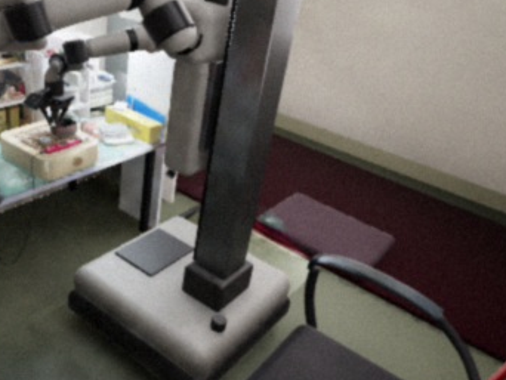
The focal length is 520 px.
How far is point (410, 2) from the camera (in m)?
2.532
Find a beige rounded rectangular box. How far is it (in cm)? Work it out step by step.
Position in the image: (85, 154)
Opposite edges: (0, 135), (93, 165)
Span in pixels = √((93 - 0)² + (165 - 135)²) = 98 px
True span ≈ 28.2 cm
Distance = focal length · true span / span in pixels = 520 · 28.2 / 98 = 149.6 cm
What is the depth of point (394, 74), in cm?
268.3
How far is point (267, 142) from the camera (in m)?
1.241
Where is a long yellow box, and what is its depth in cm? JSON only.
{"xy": [151, 136], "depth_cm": 178.8}
